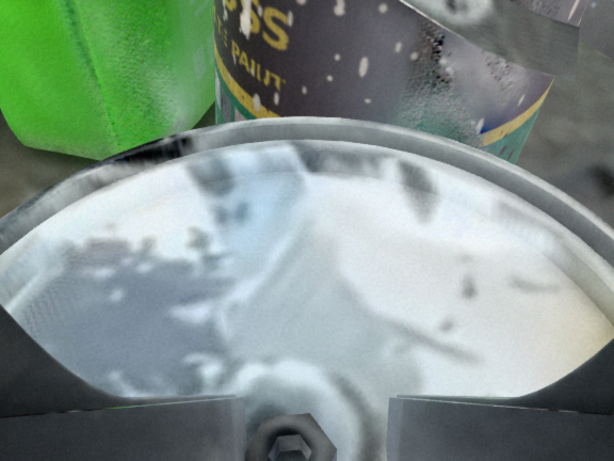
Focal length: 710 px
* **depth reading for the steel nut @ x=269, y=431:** 0.120 meters
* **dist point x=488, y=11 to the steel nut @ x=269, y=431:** 0.164 meters
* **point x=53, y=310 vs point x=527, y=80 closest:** point x=53, y=310
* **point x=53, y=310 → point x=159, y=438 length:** 0.097 meters
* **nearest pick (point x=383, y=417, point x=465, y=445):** point x=465, y=445
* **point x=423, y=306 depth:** 0.148 meters
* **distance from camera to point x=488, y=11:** 0.228 meters
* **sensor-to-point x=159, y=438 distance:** 0.060 meters
